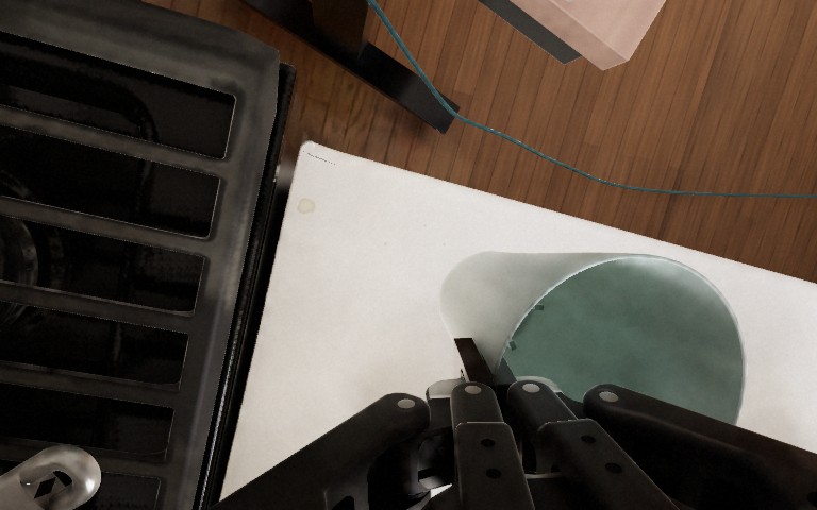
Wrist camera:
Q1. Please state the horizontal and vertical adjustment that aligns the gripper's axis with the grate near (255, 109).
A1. Left by 0.110 m and up by 0.102 m.

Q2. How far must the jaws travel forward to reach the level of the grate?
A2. 0.142 m.

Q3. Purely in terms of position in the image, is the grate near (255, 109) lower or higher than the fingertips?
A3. Higher.

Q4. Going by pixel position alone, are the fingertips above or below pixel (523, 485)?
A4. Above.

